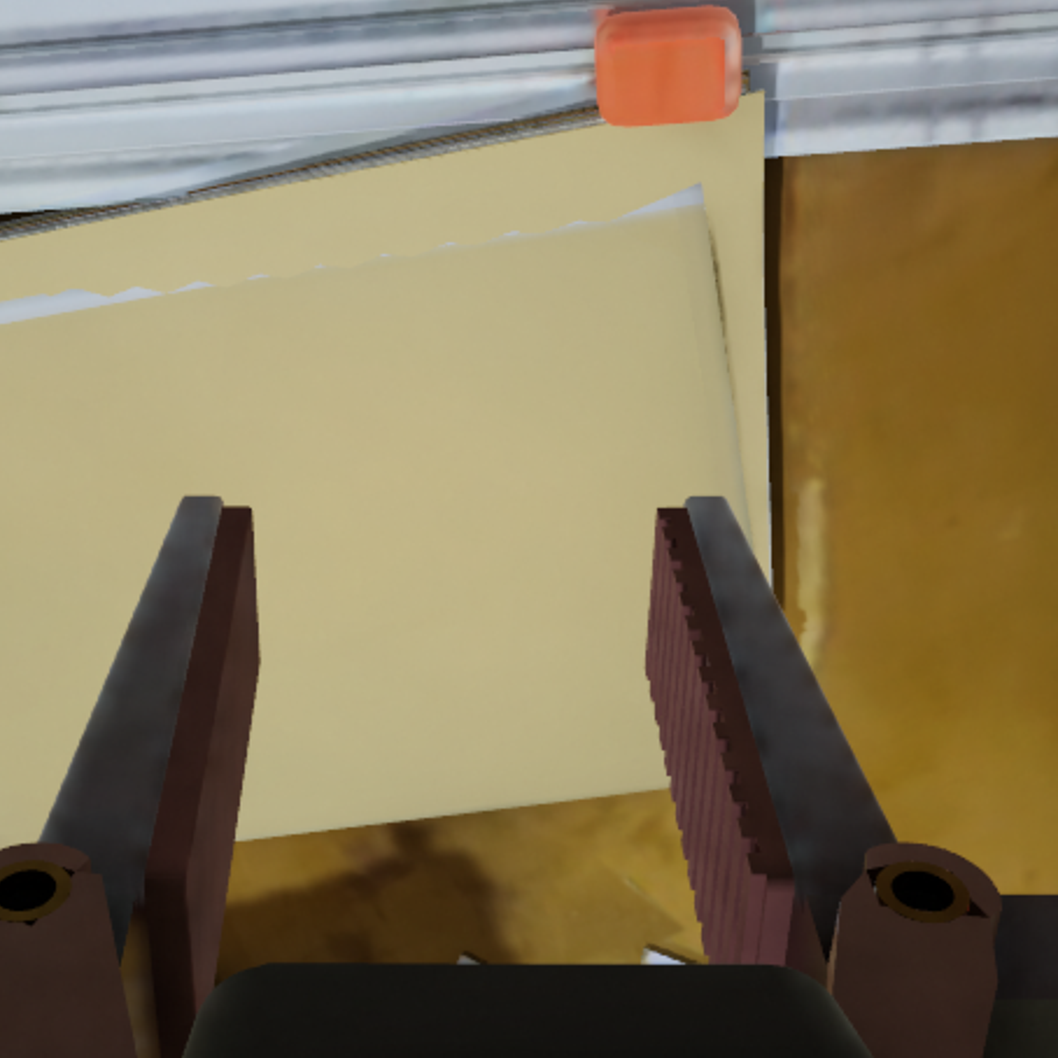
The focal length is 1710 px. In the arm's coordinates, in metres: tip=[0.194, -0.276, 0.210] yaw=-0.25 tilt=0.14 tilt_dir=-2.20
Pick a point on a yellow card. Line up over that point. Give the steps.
Yellow card: pixel (297, 210)
Going straight down, the gripper lands at: (483, 49)
Offset right in the image ≈ -0.034 m
Offset up in the image ≈ -0.030 m
Image right, in the arm's axes = (cos(yaw), sin(yaw)) = (cos(-0.25), sin(-0.25)) = (0.969, -0.247)
Image up, in the arm's axes = (-sin(yaw), cos(yaw)) = (0.247, 0.969)
Move = offset right × image right + offset up × image up = -0.034 × (0.969, -0.247) + (-0.030) × (0.247, 0.969) = (-0.040, -0.021) m
New position = tip + move = (0.194, -0.276) + (-0.040, -0.021) = (0.154, -0.297) m
Distance to move = √((-0.040)² + (-0.021)²) = 0.045 m
Lined up before the move (within 0.02 m)? 0.045 ≥ 0.02, so no
